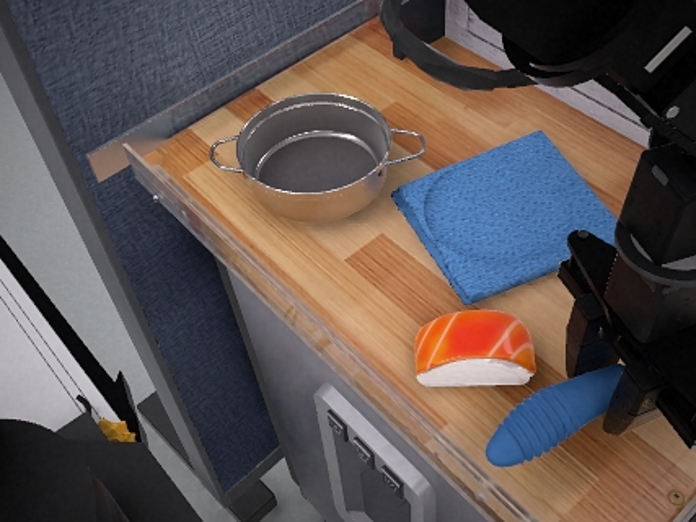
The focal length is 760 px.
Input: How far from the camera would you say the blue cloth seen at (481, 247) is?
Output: 18.0 inches
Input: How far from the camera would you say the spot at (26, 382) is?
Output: 16.8 inches
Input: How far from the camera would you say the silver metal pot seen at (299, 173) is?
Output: 20.2 inches
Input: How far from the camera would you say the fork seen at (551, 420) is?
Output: 13.4 inches
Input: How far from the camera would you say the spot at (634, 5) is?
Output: 6.7 inches
